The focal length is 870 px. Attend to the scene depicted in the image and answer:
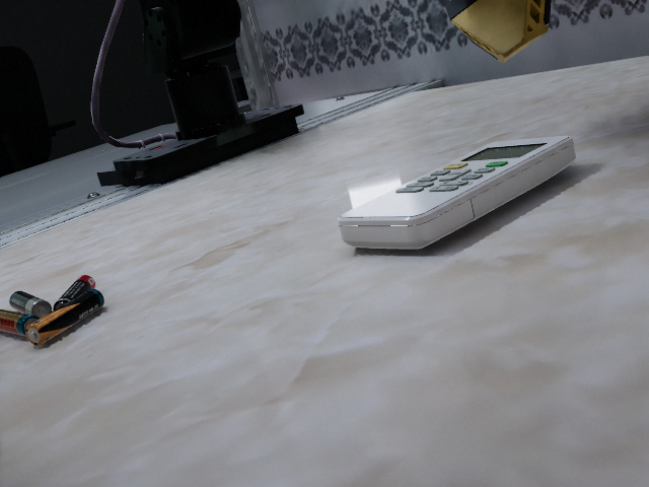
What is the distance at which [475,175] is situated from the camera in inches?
15.84

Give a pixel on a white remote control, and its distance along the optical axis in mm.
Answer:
(507, 172), 400 mm

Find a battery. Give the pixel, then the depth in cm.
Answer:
(78, 312), 39.8 cm

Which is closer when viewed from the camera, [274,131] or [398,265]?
[398,265]

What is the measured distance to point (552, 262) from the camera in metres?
0.317

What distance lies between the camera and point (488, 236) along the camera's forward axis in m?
0.368

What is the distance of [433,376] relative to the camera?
0.249 m

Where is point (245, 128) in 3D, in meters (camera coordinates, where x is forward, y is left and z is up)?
(0.839, 0.076, 0.111)

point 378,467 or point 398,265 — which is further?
point 398,265

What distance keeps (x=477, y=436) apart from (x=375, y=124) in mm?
613

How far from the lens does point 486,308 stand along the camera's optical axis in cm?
28.9

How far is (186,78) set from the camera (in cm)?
81.0

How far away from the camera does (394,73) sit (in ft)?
3.551

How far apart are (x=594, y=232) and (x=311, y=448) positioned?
16.6 cm

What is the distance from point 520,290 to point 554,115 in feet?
1.131

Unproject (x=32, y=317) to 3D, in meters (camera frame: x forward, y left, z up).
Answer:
(0.395, 0.133, -0.034)

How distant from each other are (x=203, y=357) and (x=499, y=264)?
0.116m

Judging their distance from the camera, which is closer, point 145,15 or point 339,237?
point 339,237

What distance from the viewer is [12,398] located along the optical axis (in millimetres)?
323
